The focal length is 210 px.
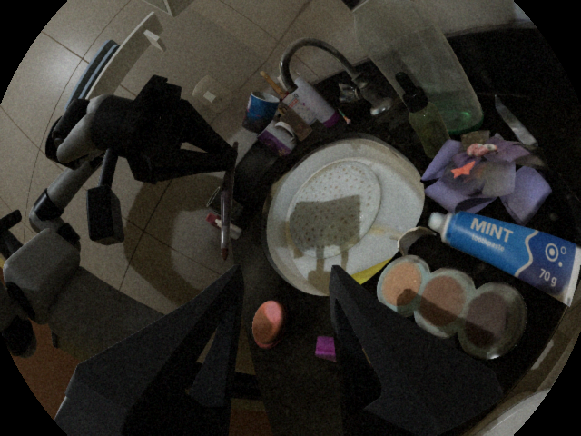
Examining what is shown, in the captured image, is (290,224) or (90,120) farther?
(290,224)

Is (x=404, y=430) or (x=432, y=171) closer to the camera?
(x=404, y=430)

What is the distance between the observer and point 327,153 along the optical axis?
0.491 m

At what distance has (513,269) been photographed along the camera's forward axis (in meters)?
0.080

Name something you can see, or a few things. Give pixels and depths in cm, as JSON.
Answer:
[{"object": "blue printed container", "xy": [257, 116], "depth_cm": 49.5}, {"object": "lilac hair bow", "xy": [478, 153], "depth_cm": 11.6}, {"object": "small green bottle", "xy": [437, 133], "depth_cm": 16.3}, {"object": "blue toothpaste tube", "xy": [504, 252], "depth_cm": 8.7}]

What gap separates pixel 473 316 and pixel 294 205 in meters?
0.369

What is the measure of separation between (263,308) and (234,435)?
3.600 feet

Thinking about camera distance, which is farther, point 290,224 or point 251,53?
point 251,53

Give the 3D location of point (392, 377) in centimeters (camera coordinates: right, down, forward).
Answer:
(2.0, 3.2, 3.1)

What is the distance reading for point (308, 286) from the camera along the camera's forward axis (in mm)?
315

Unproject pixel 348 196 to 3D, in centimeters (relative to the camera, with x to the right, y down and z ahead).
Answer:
(9.3, -3.4, 33.7)

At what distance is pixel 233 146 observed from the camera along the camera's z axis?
0.204m

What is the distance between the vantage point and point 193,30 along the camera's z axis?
42.5 cm

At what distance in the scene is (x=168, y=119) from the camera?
0.491 feet

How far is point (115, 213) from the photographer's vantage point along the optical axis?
13.5cm

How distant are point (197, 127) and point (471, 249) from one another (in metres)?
0.245

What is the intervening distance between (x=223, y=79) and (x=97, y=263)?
0.796 meters

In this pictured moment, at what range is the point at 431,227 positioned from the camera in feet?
0.471
